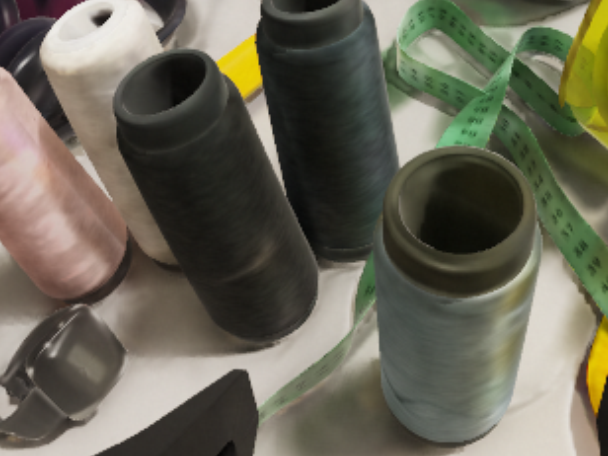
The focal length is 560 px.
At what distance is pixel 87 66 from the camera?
165mm

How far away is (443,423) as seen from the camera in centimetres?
16.5

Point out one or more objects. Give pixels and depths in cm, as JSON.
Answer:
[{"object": "black thread cone", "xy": [184, 160], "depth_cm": 14.7}, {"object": "dark grey wristwatch", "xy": [83, 376], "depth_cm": 21.8}, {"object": "pale blue-green thread cone", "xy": [437, 330], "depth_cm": 11.5}]

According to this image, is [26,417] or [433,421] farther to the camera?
[26,417]

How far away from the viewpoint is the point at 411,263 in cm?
10.5

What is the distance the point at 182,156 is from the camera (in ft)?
0.480

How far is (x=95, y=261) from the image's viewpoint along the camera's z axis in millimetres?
239

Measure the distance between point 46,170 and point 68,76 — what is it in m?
0.052

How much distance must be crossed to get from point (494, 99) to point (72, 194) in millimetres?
195

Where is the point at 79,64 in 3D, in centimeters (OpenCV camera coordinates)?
(-7.2, -4.9, 16.4)

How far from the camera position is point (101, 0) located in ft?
0.580

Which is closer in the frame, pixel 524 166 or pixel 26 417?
pixel 26 417

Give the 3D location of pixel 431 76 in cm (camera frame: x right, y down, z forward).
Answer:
(6.4, -7.9, 28.1)

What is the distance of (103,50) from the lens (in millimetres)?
164

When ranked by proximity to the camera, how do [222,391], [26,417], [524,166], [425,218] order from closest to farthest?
[222,391]
[425,218]
[26,417]
[524,166]

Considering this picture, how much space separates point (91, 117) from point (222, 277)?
0.069 metres

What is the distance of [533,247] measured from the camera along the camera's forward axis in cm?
11.0

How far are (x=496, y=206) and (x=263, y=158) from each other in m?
0.078
